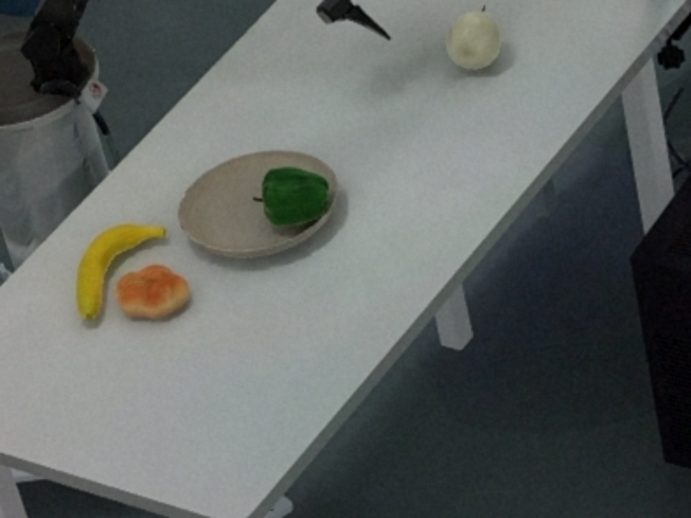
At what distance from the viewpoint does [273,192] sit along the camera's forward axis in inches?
168.70

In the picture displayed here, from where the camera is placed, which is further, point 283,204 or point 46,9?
point 46,9

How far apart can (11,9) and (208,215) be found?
1962 millimetres

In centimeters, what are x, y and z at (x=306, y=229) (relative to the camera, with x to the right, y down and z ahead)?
(-5.2, -4.0, 431.5)

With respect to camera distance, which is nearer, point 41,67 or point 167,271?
point 167,271

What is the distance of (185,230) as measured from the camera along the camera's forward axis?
14.173ft

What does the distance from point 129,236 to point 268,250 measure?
204mm

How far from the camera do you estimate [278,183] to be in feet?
14.102

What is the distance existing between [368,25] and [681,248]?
586 millimetres

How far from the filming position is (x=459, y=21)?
4504 mm

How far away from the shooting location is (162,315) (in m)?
4.225

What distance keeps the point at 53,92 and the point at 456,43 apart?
61.6cm

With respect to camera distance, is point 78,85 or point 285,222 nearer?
point 285,222

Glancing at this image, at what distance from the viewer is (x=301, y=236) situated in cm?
426.9

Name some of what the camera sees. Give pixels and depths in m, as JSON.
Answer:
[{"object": "green pepper", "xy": [310, 194], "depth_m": 4.288}, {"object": "pale yellow pear", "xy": [480, 41], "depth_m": 4.486}, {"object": "yellow banana", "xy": [88, 271], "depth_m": 4.282}]

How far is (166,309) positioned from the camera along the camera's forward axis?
422.3 centimetres

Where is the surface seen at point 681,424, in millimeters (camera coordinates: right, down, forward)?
(503, 248, 4846)

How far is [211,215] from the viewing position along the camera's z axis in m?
4.379
